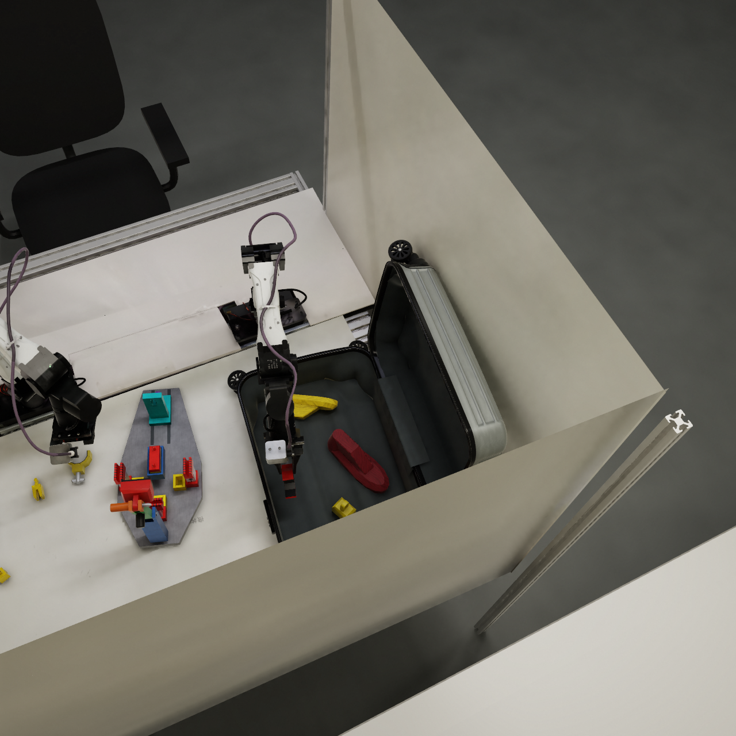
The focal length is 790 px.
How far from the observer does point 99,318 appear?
2.104 m

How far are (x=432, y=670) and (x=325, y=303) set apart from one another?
1.196 m

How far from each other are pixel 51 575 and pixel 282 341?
2.492ft

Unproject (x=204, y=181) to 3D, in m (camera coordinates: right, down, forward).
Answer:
(-0.688, -0.786, 3.345)

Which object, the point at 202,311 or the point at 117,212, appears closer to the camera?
the point at 202,311

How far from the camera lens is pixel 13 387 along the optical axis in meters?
1.609

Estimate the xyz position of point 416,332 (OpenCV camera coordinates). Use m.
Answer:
(0.116, -0.084, 1.887)

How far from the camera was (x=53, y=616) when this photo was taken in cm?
174.4

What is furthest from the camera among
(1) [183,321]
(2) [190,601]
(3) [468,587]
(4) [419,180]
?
(1) [183,321]

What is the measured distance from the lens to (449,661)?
2.477 m

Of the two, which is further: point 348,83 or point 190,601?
point 348,83

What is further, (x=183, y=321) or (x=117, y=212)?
(x=117, y=212)

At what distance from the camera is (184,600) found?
102.2cm

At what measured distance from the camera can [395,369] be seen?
1.934 meters

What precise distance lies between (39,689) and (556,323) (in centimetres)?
95.8

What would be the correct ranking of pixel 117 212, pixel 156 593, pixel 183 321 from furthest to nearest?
pixel 117 212 → pixel 183 321 → pixel 156 593

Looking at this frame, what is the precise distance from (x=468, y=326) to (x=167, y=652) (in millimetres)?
867

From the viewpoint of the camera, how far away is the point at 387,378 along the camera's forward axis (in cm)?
192.0

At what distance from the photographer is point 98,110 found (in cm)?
261.1

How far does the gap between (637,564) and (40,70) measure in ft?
8.162

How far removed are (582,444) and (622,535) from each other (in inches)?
66.02

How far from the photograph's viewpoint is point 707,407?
116.94 inches

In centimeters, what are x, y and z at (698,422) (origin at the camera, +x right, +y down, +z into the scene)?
(122.5, 20.4, 293.7)
